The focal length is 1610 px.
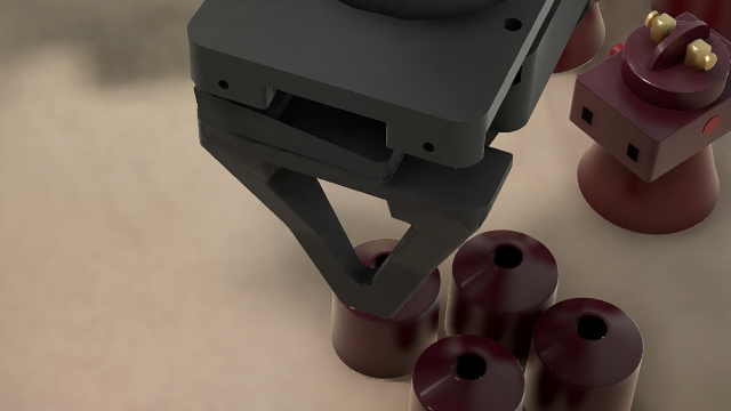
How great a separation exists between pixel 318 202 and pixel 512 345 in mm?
91

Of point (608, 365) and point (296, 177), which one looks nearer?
point (296, 177)

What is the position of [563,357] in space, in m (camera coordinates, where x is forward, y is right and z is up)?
(0.420, 0.052, -0.040)

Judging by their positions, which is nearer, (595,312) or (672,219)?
(595,312)

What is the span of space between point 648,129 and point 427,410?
105mm

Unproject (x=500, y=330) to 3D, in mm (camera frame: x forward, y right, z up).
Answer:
(439, 37, -34)

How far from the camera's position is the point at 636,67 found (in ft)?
1.496

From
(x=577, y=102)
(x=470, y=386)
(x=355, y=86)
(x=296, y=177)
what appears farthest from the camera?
(x=577, y=102)

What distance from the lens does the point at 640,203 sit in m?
0.482

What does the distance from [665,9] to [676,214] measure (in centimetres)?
9.3

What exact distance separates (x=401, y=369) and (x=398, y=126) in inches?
5.63

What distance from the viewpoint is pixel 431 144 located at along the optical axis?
0.321 metres

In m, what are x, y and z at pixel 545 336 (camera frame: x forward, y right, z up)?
(0.426, 0.048, -0.035)

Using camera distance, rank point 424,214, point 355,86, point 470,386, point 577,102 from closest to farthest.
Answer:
point 355,86, point 424,214, point 470,386, point 577,102

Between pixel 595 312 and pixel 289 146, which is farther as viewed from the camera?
pixel 595 312

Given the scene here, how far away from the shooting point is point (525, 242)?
44.5 centimetres

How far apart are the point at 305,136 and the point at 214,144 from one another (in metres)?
0.024

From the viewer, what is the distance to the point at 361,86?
12.47 inches

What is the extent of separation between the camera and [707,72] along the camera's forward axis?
0.455m

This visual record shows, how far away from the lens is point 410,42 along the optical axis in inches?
12.80

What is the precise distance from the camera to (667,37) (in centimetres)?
45.2

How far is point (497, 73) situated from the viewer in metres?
0.319

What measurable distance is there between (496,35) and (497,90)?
1.6 centimetres
